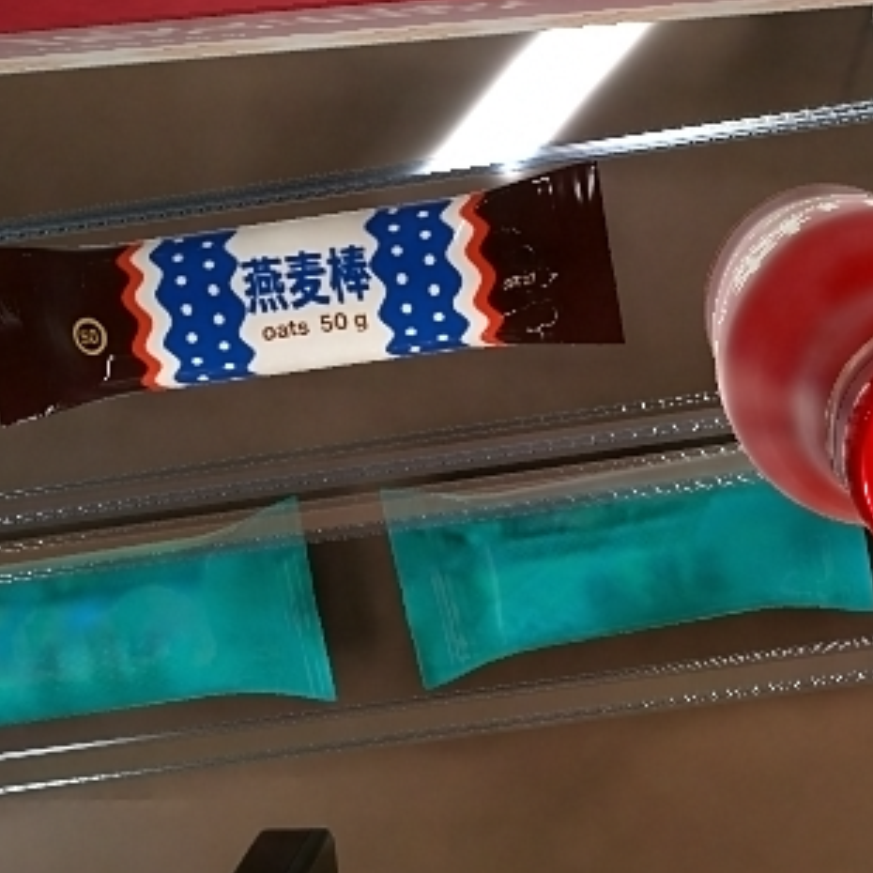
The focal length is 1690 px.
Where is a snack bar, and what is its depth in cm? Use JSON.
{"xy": [136, 308], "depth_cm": 36.1}
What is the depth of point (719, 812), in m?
0.48
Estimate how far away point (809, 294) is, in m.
0.25
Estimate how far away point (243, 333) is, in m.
0.36
